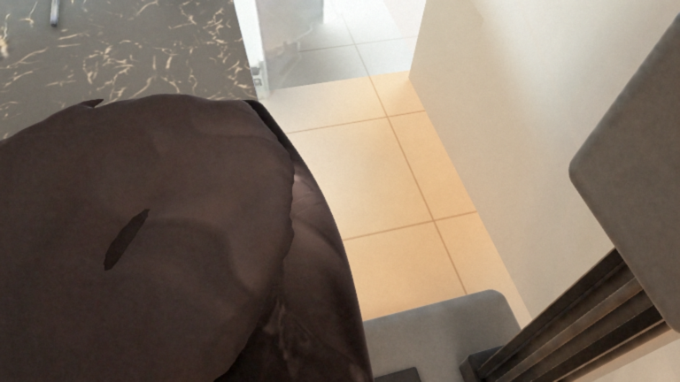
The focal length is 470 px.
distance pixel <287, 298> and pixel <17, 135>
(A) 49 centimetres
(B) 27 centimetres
B
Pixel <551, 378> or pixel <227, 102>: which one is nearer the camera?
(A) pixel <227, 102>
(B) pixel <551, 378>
A
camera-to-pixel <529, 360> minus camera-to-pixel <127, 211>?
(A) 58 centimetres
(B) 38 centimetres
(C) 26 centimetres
B
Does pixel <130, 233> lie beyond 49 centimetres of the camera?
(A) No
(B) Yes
A
